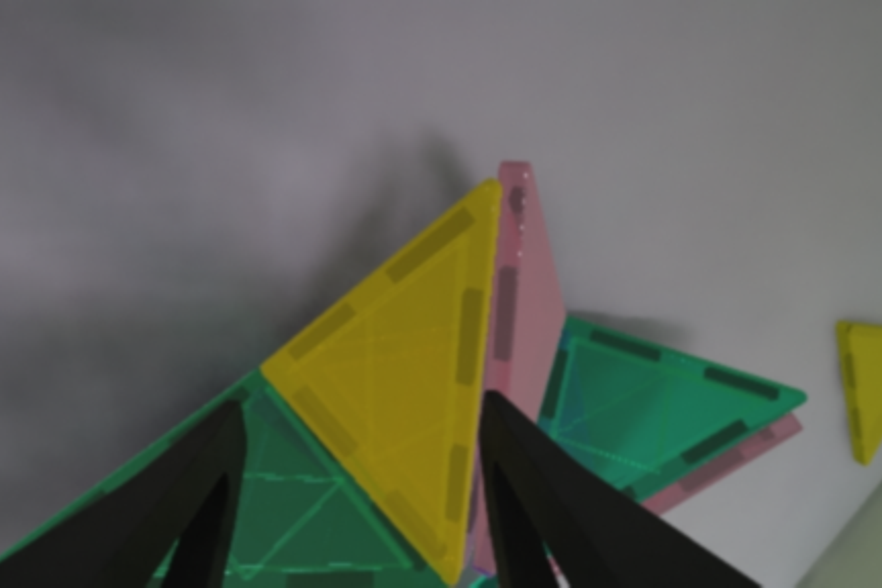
Q1. Are the gripper and the point at (221, 47) aligned to within 2 inches?
A1. nope

Q2. distance from camera to the point at (756, 148) in inches? Write numbers in words.
A2. seven inches

Q3. Tell me whether the point at (756, 148) is left or right of the end effector.
A3. right

Q4. tell me up or down in the wrist image to point at the point at (756, 148)
A4. up

